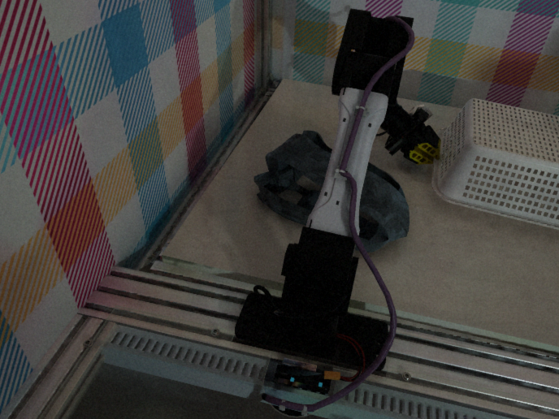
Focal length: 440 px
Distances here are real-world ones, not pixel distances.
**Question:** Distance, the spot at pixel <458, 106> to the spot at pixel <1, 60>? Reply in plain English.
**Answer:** About 104.2 cm apart.

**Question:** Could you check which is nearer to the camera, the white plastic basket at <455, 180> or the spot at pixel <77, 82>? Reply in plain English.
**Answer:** Should be the spot at pixel <77, 82>.

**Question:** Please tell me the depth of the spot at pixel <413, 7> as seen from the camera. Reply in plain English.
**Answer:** Looks like 101.9 cm.

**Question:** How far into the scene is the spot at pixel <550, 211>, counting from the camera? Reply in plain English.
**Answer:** The camera is 73.2 cm from the spot at pixel <550, 211>.

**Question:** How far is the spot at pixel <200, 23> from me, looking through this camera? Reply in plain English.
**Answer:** Approximately 80.1 cm.

